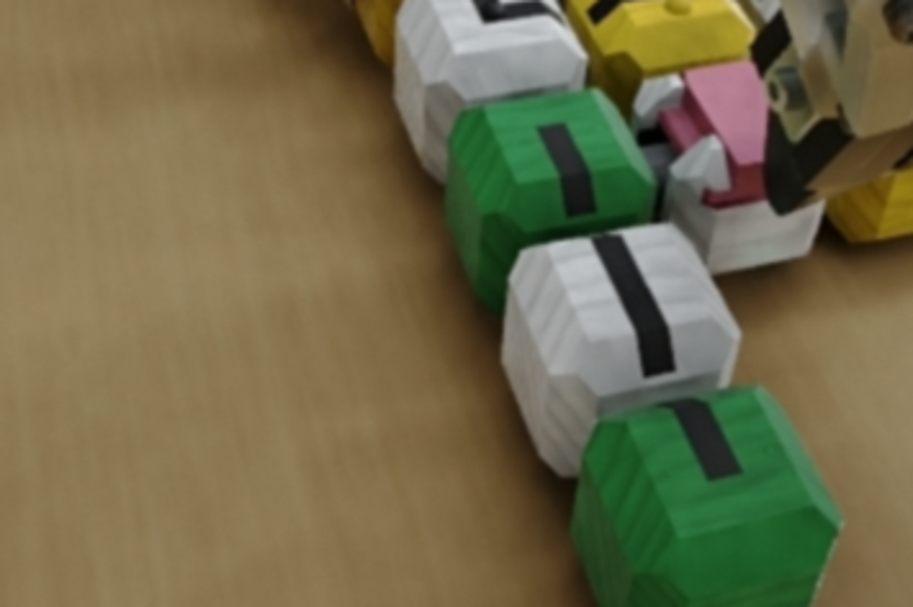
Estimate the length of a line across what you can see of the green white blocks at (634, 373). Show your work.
True size: about 3.4 cm
Endpoints: (525, 417), (738, 332)
Apparent size = sqrt((738 - 525)^2 + (417 - 332)^2) = 229 px
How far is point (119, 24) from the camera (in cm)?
29.7
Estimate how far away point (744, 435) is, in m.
0.196
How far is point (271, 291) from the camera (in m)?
0.248
